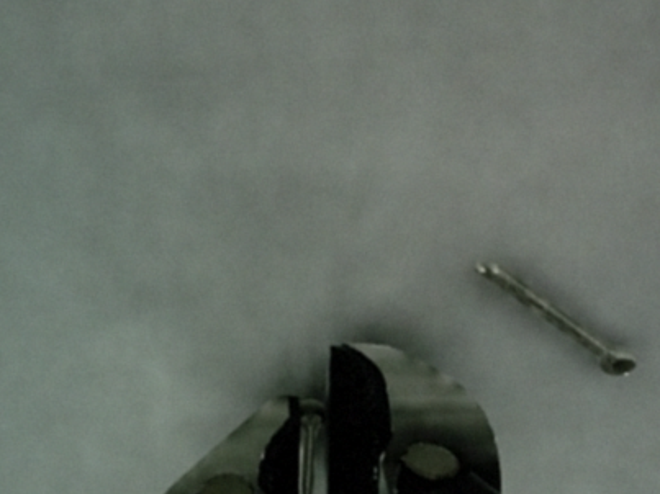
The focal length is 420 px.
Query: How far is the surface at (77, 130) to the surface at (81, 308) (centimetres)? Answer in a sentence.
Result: distance from the surface at (77, 130) to the surface at (81, 308) is roughly 4.3cm
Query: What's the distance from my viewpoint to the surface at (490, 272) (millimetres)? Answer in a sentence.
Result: In this image, the depth of the surface at (490, 272) is roughly 98mm.
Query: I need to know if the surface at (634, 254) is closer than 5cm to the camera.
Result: no
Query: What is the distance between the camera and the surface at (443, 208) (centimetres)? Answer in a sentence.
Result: The camera is separated from the surface at (443, 208) by 9.3cm.
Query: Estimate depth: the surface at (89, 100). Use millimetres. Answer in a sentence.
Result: The range from the camera to the surface at (89, 100) is 74mm.
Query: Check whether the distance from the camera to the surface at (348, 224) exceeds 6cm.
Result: yes
